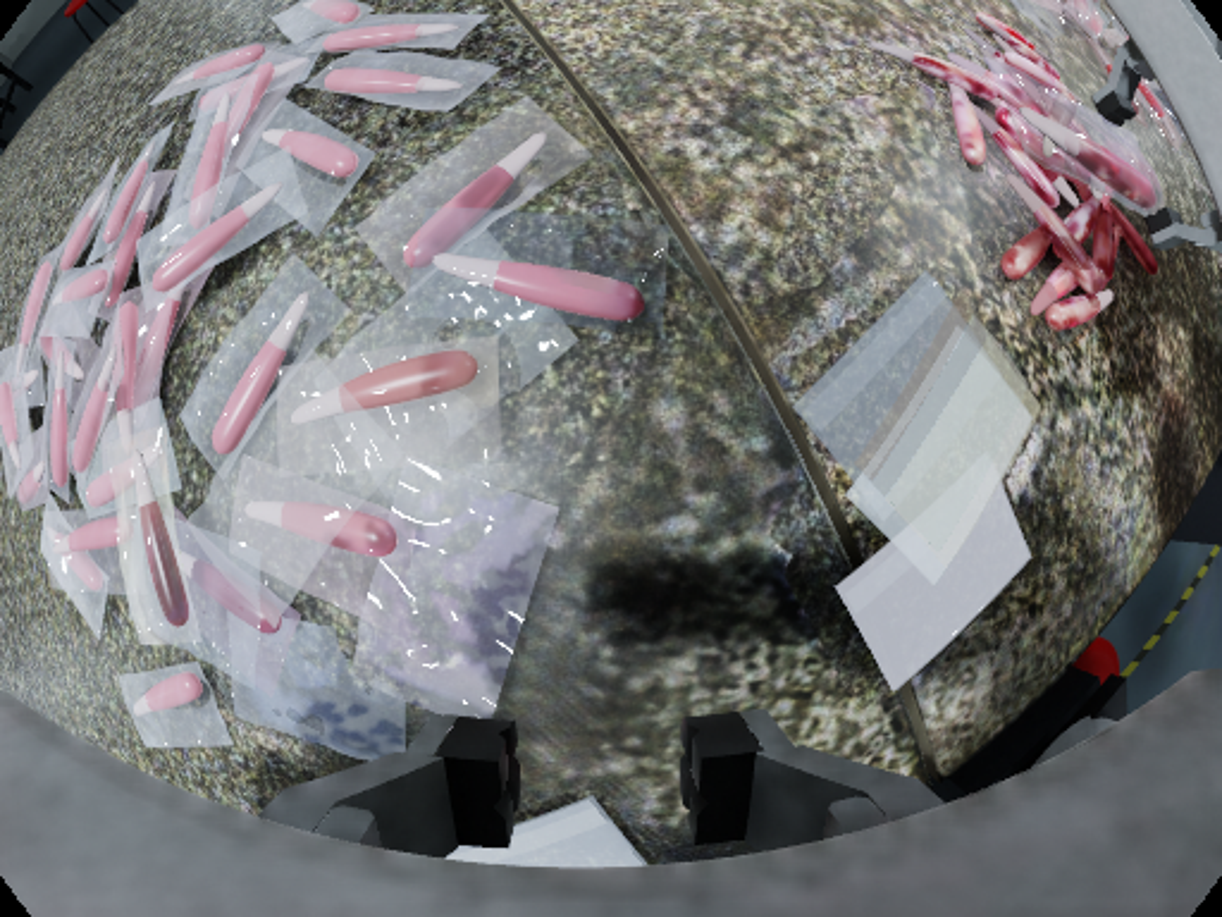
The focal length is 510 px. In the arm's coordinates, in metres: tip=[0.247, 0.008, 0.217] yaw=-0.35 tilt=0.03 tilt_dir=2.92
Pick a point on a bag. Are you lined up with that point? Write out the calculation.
Bag: at (278, 531)
Where the gripper would land: (604, 582)
Error right in the image: about -0.153 m
Error up in the image: about 0.024 m
Image right, in the arm's axes = (cos(yaw), sin(yaw)) = (cos(-0.35), sin(-0.35)) = (0.939, -0.343)
Image up, in the arm's axes = (-sin(yaw), cos(yaw)) = (0.343, 0.939)
Move = error right * image right + error up * image up = -0.153 * (0.939, -0.343) + 0.024 * (0.343, 0.939) = (-0.135, 0.075) m
Goal = tip + move = (0.247, 0.008) + (-0.135, 0.075) = (0.112, 0.083) m
Distance to move = sqrt((-0.135)^2 + 0.075^2) = 0.154 m
Lined up (within 0.02 m)? 0.154 >= 0.02, so no
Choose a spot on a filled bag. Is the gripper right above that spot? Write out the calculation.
Filled bag: at (476, 261)
Where the gripper would land: (604, 582)
Error right in the image: about -0.056 m
Error up in the image: about 0.144 m
Image right, in the arm's axes = (cos(yaw), sin(yaw)) = (cos(-0.35), sin(-0.35)) = (0.939, -0.343)
Image up, in the arm's axes = (-sin(yaw), cos(yaw)) = (0.343, 0.939)
Move = error right * image right + error up * image up = -0.056 * (0.939, -0.343) + 0.144 * (0.343, 0.939) = (-0.003, 0.154) m
Goal = tip + move = (0.247, 0.008) + (-0.003, 0.154) = (0.244, 0.162) m
Distance to move = sqrt((-0.003)^2 + 0.154^2) = 0.154 m
Lined up (within 0.02 m)? 0.154 >= 0.02, so no
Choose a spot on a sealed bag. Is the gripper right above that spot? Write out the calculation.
Sealed bag: at (256, 197)
Where the gripper would land: (604, 582)
Error right in the image: about -0.192 m
Error up in the image: about 0.203 m
Image right, in the arm's axes = (cos(yaw), sin(yaw)) = (cos(-0.35), sin(-0.35)) = (0.939, -0.343)
Image up, in the arm's axes = (-sin(yaw), cos(yaw)) = (0.343, 0.939)
Move = error right * image right + error up * image up = -0.192 * (0.939, -0.343) + 0.203 * (0.343, 0.939) = (-0.111, 0.256) m
Goal = tip + move = (0.247, 0.008) + (-0.111, 0.256) = (0.136, 0.264) m
Distance to move = sqrt((-0.111)^2 + 0.256^2) = 0.279 m
Lined up (within 0.02 m)? 0.279 >= 0.02, so no
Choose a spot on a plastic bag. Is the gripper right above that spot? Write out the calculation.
Plastic bag: at (953, 411)
Where the gripper would land: (604, 582)
Error right in the image: about 0.179 m
Error up in the image: about 0.079 m
Image right, in the arm's axes = (cos(yaw), sin(yaw)) = (cos(-0.35), sin(-0.35)) = (0.939, -0.343)
Image up, in the arm's axes = (-sin(yaw), cos(yaw)) = (0.343, 0.939)
Move = error right * image right + error up * image up = 0.179 * (0.939, -0.343) + 0.079 * (0.343, 0.939) = (0.195, 0.013) m
Goal = tip + move = (0.247, 0.008) + (0.195, 0.013) = (0.442, 0.021) m
Distance to move = sqrt(0.195^2 + 0.013^2) = 0.195 m
Lined up (within 0.02 m)? 0.195 >= 0.02, so no
